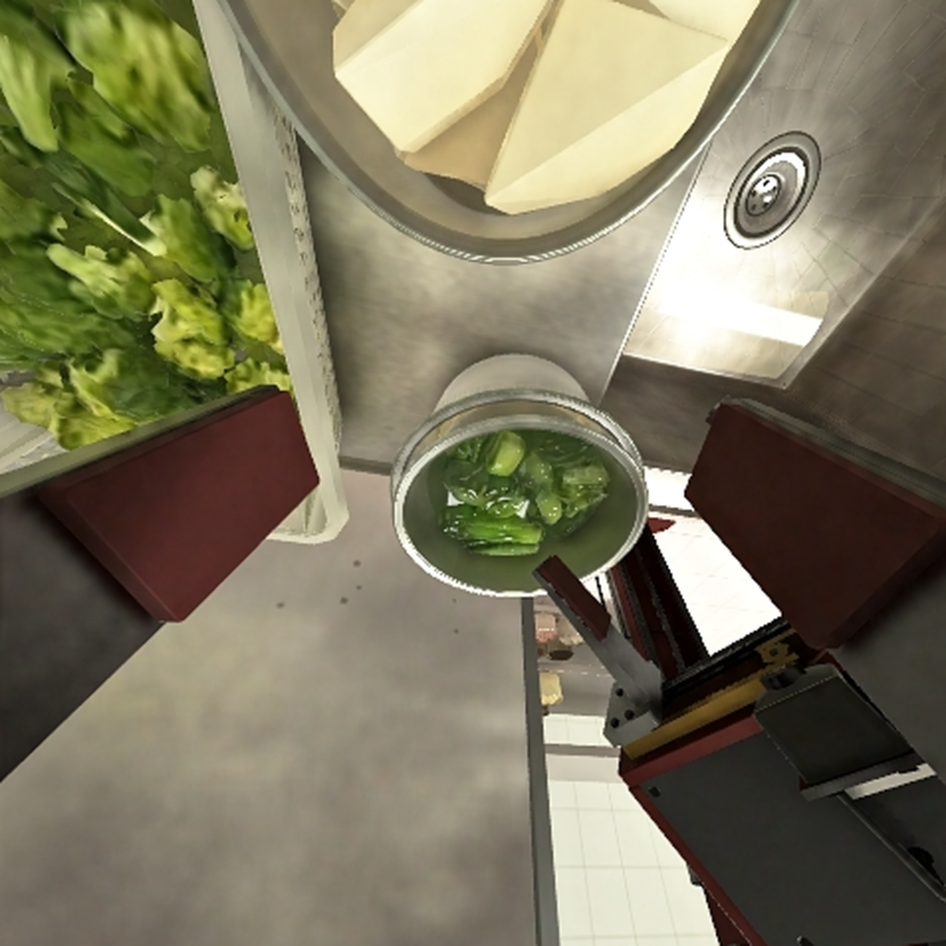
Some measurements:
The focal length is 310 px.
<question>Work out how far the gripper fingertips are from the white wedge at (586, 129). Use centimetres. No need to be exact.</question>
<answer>11 centimetres, roughly.</answer>
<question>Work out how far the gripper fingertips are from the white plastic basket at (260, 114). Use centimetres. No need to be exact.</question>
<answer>15 centimetres, roughly.</answer>
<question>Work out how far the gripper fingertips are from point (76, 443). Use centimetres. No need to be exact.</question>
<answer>36 centimetres, roughly.</answer>
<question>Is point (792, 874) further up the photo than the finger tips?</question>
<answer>No.</answer>
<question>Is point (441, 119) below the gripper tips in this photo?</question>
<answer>No.</answer>
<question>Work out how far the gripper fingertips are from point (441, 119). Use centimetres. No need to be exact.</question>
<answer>12 centimetres, roughly.</answer>
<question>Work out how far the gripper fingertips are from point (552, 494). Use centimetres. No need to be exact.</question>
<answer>16 centimetres, roughly.</answer>
